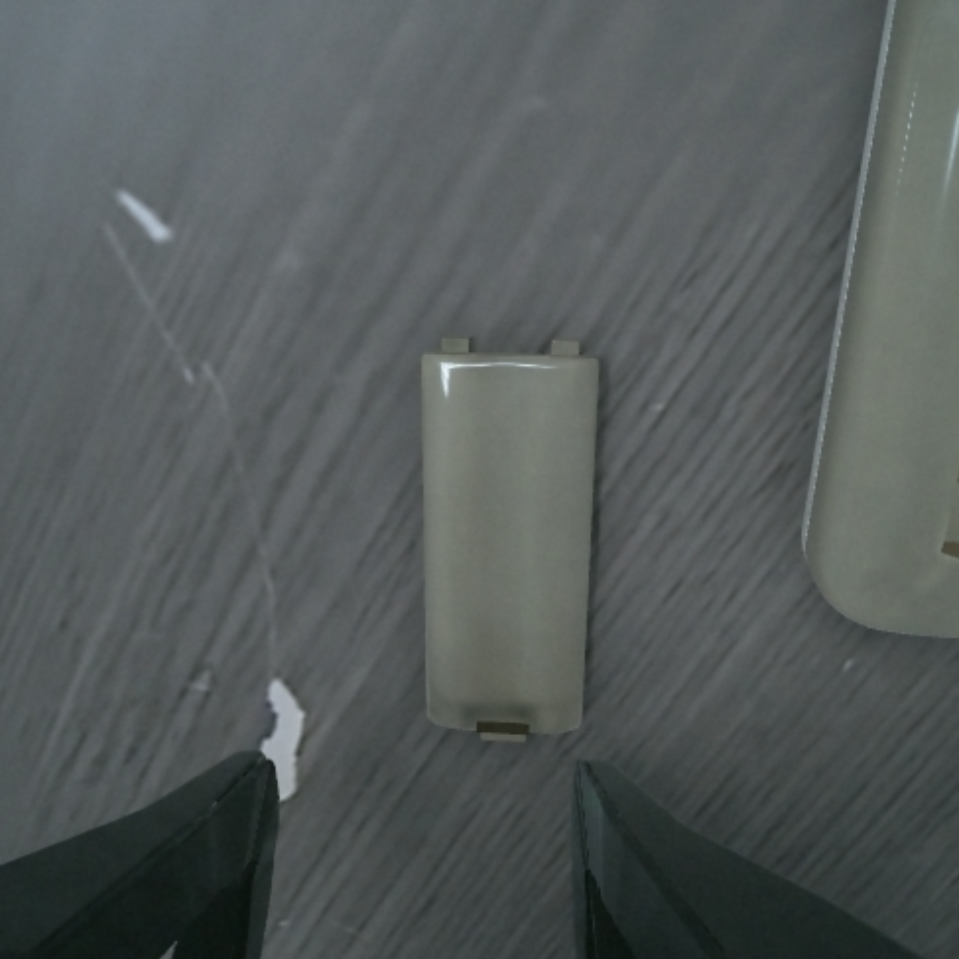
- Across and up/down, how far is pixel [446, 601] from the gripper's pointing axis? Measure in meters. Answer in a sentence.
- Move the gripper 0.003 meters to the right and 0.022 meters up.
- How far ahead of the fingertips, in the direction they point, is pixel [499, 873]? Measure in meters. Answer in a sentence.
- Projected onto the approach axis, the distance from the fingertips to pixel [499, 873] comes to 0.028 meters.
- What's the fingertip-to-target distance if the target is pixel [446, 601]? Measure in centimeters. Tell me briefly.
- Pixel [446, 601] is located 2.8 centimeters from the end effector's fingertips.
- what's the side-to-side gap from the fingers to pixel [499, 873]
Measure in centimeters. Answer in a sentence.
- The left/right gap between the gripper fingers and pixel [499, 873] measures 1.1 centimeters to the right.
